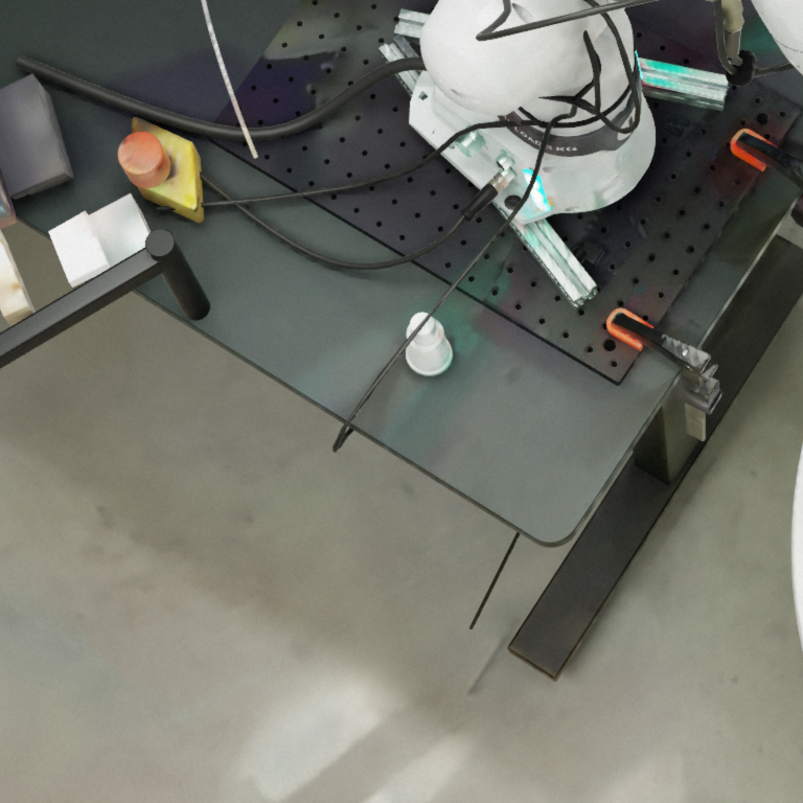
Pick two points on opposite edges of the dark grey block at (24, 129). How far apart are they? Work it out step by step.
Physical size: about 10.2 cm
Opposite edges: (9, 84), (44, 190)
Size in the image = sqrt((44 - 9)^2 + (190 - 84)^2) = 112 px
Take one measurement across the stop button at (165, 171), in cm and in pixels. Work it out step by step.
Physical size: about 6.5 cm
Opposite edges: (152, 201), (182, 138)
Size in the image = sqrt((182 - 152)^2 + (201 - 138)^2) = 70 px
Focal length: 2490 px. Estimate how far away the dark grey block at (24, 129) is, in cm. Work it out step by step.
Depth = focal length * physical size / size in the image = 2490 * 10.2 / 112 = 226.8 cm
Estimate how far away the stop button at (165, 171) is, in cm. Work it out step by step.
Depth = focal length * physical size / size in the image = 2490 * 6.5 / 70 = 231.2 cm
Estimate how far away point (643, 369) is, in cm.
221.9
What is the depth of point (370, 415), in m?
2.243
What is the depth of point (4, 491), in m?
3.176
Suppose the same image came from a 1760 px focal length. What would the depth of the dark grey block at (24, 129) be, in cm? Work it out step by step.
Depth = focal length * physical size / size in the image = 1760 * 10.2 / 112 = 160.3 cm
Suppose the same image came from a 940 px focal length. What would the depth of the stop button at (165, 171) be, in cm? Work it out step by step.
Depth = focal length * physical size / size in the image = 940 * 6.5 / 70 = 87.3 cm
